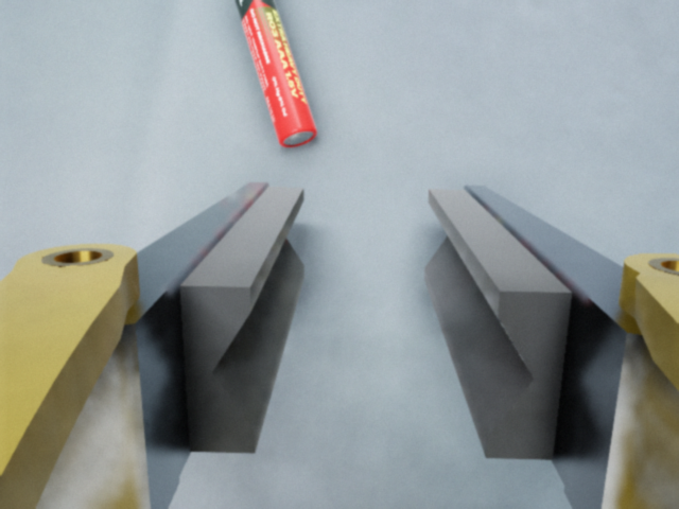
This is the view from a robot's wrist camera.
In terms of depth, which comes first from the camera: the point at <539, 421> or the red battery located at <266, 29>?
point at <539, 421>
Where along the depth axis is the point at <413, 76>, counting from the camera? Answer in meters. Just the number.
0.166
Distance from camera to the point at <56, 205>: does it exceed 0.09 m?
Yes
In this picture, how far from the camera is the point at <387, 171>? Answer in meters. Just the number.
0.161
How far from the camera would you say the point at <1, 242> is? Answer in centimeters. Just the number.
16.1
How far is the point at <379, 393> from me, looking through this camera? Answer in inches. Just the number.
6.0
